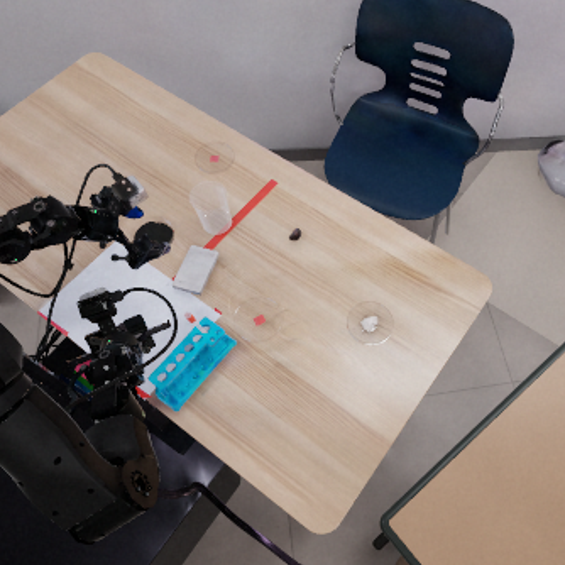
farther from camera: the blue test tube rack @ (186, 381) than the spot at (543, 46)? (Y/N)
N.
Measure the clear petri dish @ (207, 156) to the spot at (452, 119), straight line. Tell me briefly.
Roughly 84.7 centimeters in a straight line.
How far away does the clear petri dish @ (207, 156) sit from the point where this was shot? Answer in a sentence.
I'd say 124.0 centimeters.
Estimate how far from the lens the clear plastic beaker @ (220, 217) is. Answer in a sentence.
I'd say 108.2 centimeters.
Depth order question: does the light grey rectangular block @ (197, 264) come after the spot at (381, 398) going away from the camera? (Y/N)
Y.
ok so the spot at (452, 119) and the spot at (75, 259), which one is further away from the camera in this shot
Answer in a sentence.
The more distant is the spot at (452, 119).
